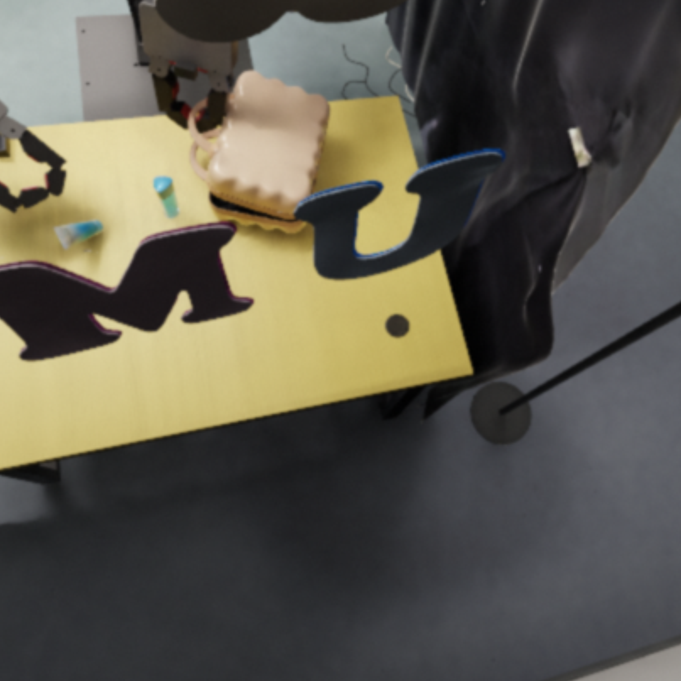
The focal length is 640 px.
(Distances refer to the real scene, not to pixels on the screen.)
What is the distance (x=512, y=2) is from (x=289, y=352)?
1.04 meters

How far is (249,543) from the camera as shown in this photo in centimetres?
204.9

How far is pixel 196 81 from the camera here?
6.617 feet

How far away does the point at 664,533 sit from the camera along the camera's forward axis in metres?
2.13

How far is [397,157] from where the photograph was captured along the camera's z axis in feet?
5.31

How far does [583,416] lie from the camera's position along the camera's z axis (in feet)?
7.32

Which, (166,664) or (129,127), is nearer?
(129,127)

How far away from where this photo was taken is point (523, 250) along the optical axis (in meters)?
1.65

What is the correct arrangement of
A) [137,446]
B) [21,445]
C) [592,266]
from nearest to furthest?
[21,445], [137,446], [592,266]

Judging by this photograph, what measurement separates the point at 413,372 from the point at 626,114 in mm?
712

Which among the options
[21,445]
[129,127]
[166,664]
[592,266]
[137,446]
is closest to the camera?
[21,445]

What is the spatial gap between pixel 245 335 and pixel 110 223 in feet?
1.33

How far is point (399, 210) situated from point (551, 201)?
0.38 m

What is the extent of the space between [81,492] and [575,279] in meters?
1.83

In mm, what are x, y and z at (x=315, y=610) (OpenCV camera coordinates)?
(-58, 797, 2008)

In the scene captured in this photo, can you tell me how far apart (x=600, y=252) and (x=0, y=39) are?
241.8cm

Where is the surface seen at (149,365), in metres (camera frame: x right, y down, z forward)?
(-0.393, 0.046, 1.428)

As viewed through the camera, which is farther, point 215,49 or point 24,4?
point 24,4

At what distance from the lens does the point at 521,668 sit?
78.61 inches

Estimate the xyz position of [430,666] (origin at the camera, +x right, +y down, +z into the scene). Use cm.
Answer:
(28.5, 96.7, 198.4)

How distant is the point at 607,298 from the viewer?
2.37 meters

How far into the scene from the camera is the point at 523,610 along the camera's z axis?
2.04m

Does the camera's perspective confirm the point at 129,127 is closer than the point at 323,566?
Yes
